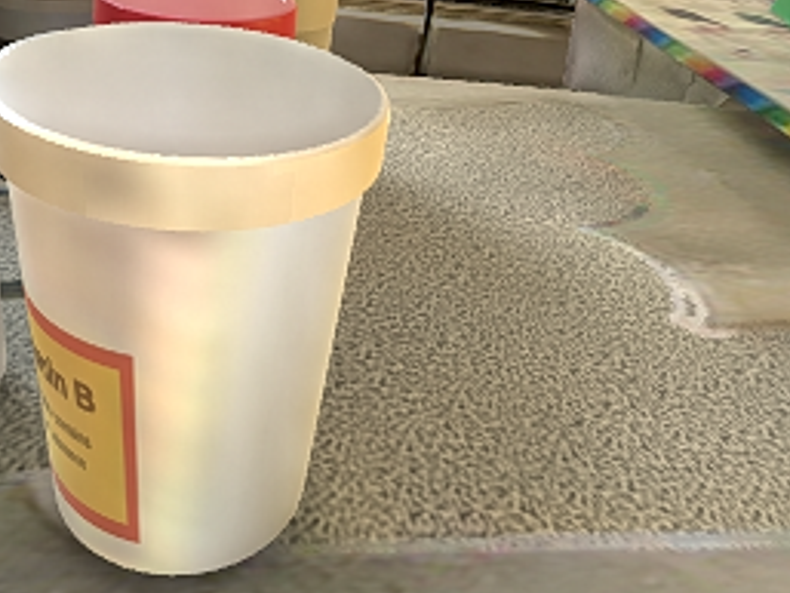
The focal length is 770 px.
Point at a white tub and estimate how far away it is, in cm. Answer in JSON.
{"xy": [133, 278], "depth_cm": 15.6}
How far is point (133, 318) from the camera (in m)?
0.161
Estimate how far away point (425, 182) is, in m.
0.448
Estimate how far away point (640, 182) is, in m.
0.480
